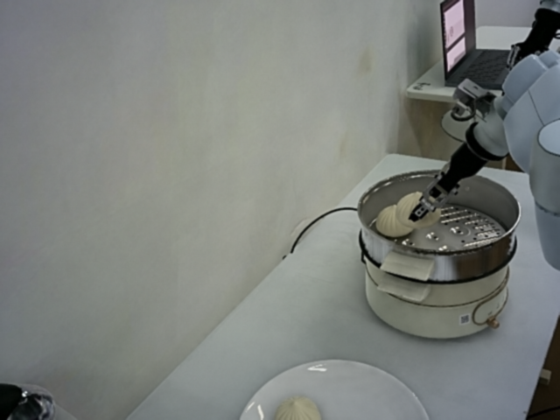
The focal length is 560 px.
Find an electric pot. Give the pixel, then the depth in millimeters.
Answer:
(378, 300), 1100 millimeters

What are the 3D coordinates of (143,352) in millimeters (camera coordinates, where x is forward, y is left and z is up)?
(1018, 248, -259)

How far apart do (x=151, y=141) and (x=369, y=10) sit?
0.843 m

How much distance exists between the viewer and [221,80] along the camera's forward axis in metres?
1.052

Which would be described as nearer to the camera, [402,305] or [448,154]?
[402,305]

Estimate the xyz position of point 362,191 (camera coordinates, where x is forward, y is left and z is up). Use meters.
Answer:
(1.583, -0.235, 0.053)

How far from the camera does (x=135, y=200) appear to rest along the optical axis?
36.55 inches

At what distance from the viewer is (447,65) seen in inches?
68.38

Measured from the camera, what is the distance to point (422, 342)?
1.060m

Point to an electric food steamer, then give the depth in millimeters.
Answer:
(471, 294), 1002 millimeters

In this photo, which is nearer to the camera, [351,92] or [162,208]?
[162,208]

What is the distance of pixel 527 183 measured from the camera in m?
1.510

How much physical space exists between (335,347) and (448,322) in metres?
0.217

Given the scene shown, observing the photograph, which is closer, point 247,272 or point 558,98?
point 558,98

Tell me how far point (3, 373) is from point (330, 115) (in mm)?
956

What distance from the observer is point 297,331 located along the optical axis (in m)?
1.128

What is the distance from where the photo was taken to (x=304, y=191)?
4.590 ft

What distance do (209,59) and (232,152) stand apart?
194mm

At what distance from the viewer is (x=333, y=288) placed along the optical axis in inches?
48.41
